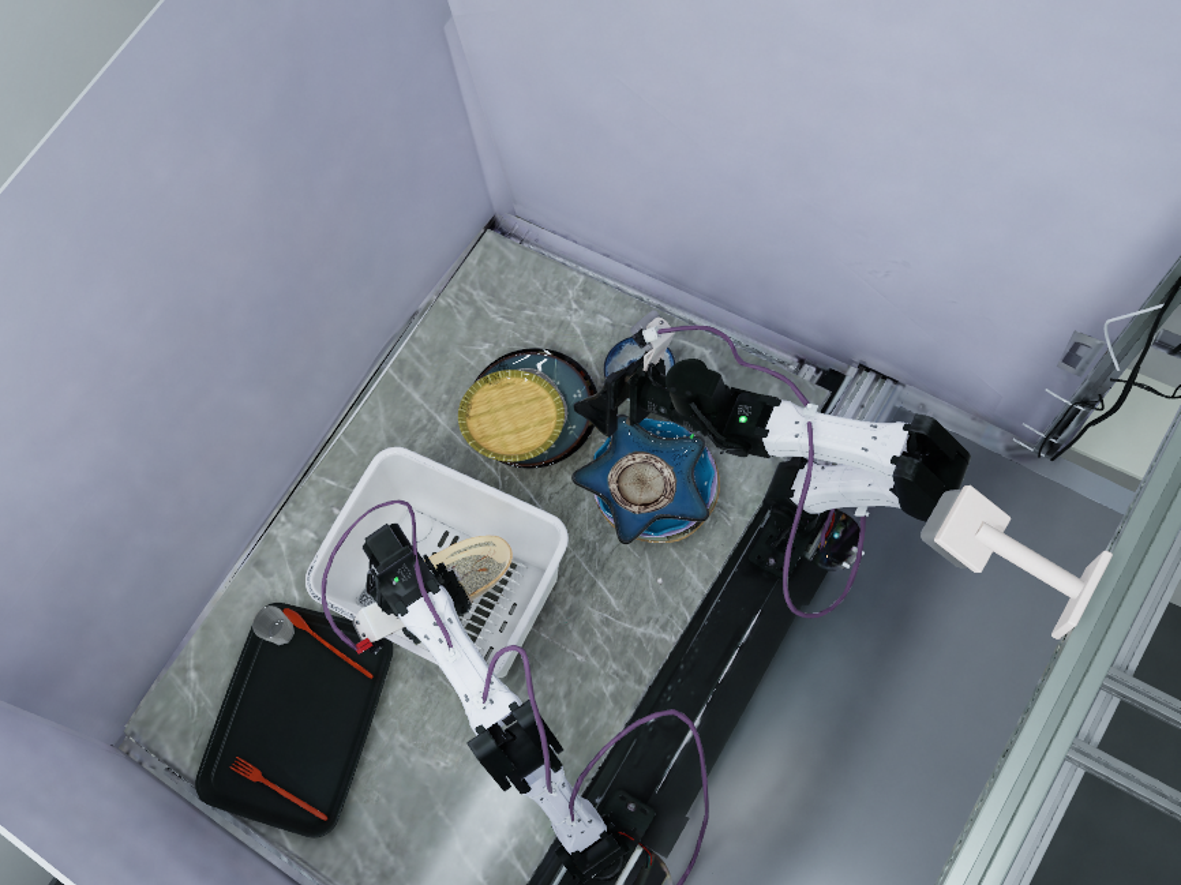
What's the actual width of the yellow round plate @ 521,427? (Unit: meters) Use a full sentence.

The breadth of the yellow round plate @ 521,427 is about 0.18 m.

